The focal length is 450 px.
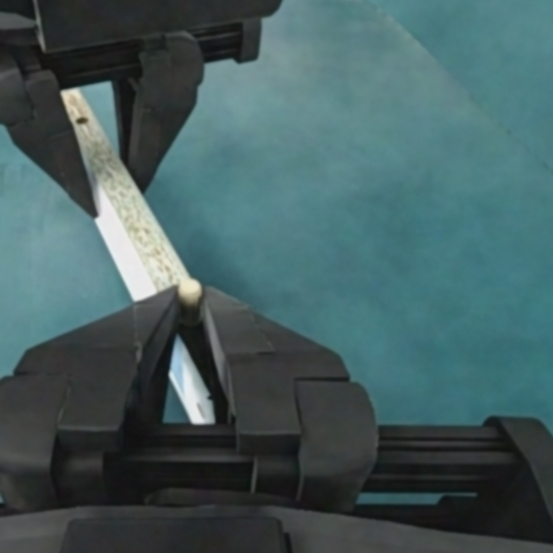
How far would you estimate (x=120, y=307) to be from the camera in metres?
0.231

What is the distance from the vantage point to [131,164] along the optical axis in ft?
0.741

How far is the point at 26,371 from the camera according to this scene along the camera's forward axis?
3.20 inches

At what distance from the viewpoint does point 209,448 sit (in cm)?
8.4

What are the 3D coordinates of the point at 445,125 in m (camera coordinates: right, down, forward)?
(0.131, -0.117, 0.407)

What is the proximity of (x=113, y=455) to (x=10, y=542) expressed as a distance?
0.094 ft

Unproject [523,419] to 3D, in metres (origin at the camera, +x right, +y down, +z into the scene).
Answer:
(0.051, 0.031, 0.100)

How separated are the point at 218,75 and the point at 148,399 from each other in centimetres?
36.5

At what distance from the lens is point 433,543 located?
0.064 metres

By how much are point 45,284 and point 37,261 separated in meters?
0.020

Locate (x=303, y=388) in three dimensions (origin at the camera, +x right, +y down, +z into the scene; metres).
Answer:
(0.004, 0.023, 0.088)

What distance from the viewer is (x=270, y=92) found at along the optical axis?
1.346ft

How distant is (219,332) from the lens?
110 mm

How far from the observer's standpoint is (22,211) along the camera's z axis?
26.9cm

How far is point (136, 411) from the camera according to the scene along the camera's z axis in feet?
0.296

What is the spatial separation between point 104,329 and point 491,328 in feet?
0.730
